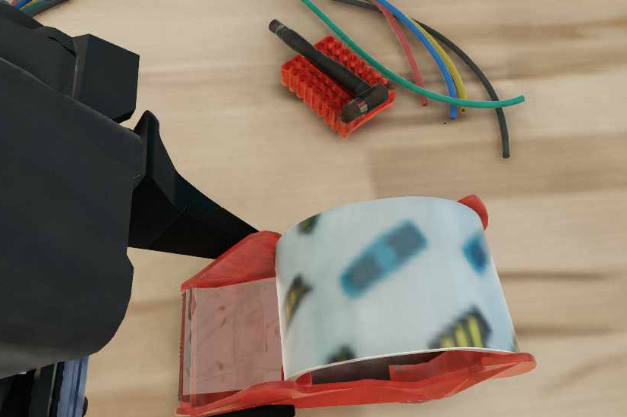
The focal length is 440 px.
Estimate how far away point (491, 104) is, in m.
0.29
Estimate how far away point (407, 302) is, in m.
0.13
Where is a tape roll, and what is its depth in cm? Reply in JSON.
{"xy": [363, 321], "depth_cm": 12.8}
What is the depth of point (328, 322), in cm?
13.4
